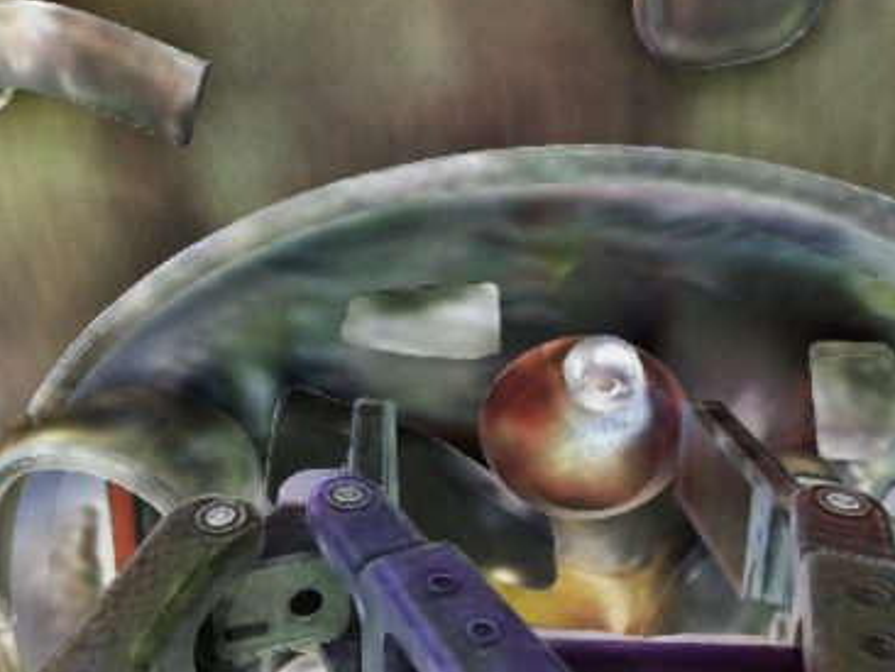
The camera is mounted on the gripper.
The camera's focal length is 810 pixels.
Q: what length is the small pale grey slab at pixel (x=448, y=328)
Use a full sentence.
A: Taking its longest dimension, the small pale grey slab at pixel (x=448, y=328) measures about 1.4 inches.
Q: Range to the small pale grey slab at pixel (x=448, y=328)? Use a full sentence.
A: The scene depth at the small pale grey slab at pixel (x=448, y=328) is 7.4 inches.
Q: distance from camera to the reddish-brown sphere at pixel (x=585, y=397)? Use a full sentence.
A: From the lens, the reddish-brown sphere at pixel (x=585, y=397) is about 6.4 inches away.
